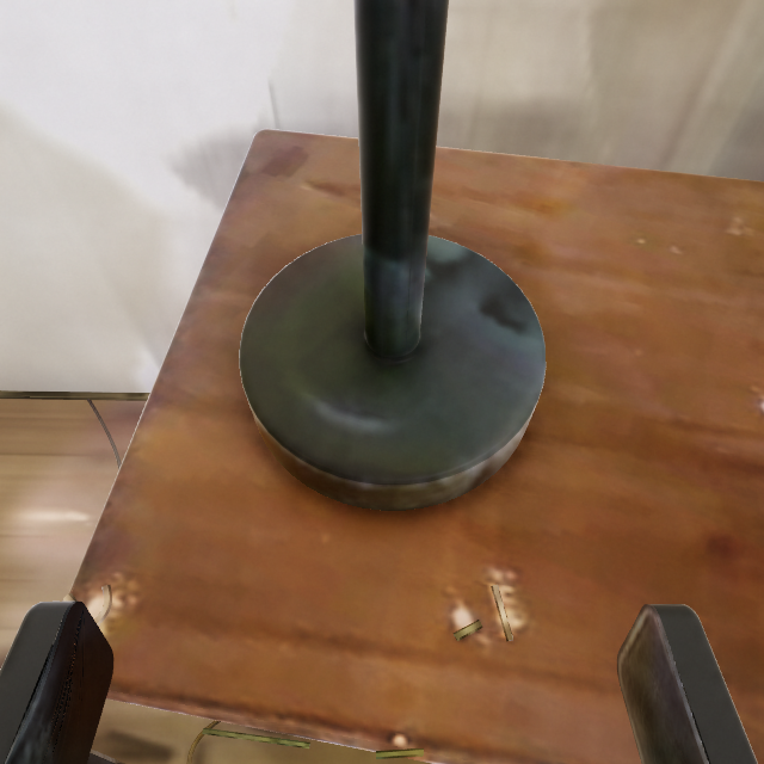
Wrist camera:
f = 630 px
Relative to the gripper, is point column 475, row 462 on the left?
No.
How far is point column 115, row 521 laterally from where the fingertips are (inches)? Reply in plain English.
4.8 in to the left to line up with point column 115, row 521.
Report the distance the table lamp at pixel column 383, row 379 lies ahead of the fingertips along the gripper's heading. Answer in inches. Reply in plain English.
Estimated 6.2 in.
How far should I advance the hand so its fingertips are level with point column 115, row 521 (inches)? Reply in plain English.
That'd be 4.6 in.
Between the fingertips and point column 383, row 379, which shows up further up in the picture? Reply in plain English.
In the picture, point column 383, row 379 appears further up.
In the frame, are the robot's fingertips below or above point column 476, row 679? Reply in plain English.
The robot's fingertips appear above point column 476, row 679 in the frame.
